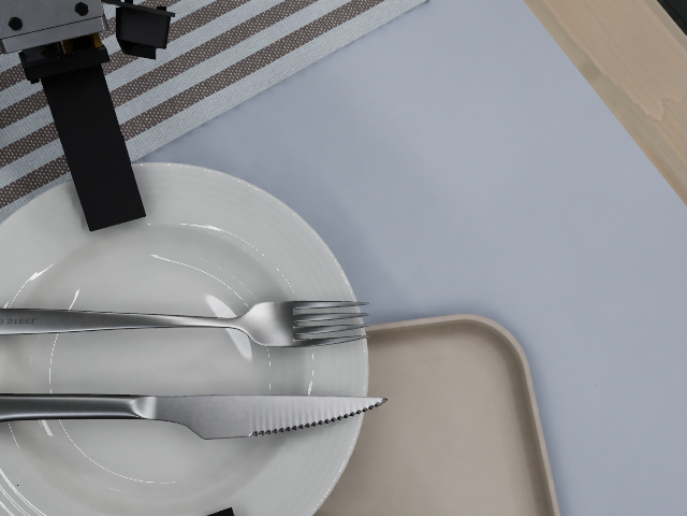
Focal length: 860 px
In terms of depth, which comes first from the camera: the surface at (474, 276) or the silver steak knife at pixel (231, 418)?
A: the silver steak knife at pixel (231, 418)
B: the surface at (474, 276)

A

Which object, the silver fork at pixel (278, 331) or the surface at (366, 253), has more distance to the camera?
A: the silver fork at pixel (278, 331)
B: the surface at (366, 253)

B

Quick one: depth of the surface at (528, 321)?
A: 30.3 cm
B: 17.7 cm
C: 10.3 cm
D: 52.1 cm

D

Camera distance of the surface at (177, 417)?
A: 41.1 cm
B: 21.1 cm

A

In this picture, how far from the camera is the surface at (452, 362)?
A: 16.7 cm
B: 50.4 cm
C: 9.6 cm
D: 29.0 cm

B

